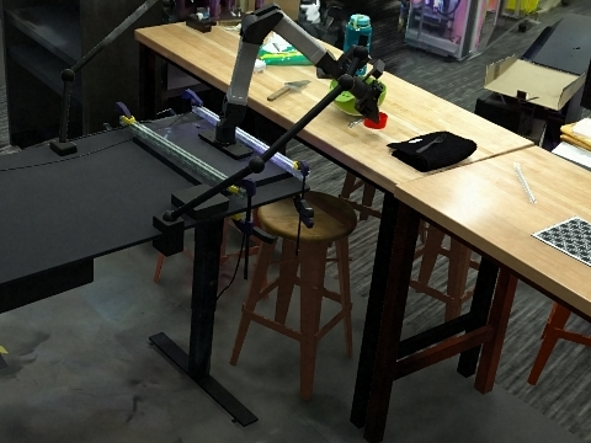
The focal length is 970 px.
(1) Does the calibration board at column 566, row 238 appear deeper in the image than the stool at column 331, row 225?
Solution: no
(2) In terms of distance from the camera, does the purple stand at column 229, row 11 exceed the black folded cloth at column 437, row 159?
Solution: yes
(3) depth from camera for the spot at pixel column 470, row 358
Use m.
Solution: 3.53 m
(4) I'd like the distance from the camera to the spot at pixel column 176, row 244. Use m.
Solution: 2.58 m
